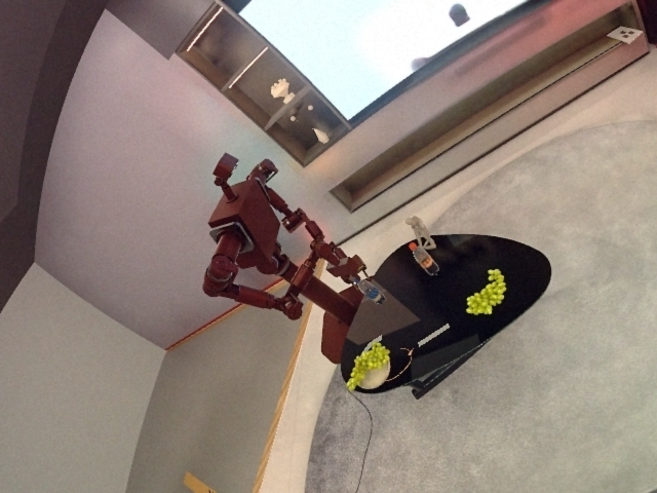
From where this photo was taken, how far away is the spot at (396, 152), in feet? No need to be exact. Tell me briefly.

Depth: 9 ft.

How far back from the lens is the blue cap cola bottle at (372, 293), in feet? No need to be exact. Answer in a sentence.

That's 5 ft.

How far is the red cap cola bottle at (419, 257) from where the picture was taken, in feet? No need to be exact. Answer in a sentence.

I'd say 5 ft.

How far does the camera sit from the beige figurine at (414, 222), in feet? No need to be exact. Tell me briefly.

Maybe 5 ft.

Next, the distance between the spot at (396, 152) and the beige figurine at (414, 222). I need it in feet. No need to be exact. Tell me briefly.

Approximately 4 ft.

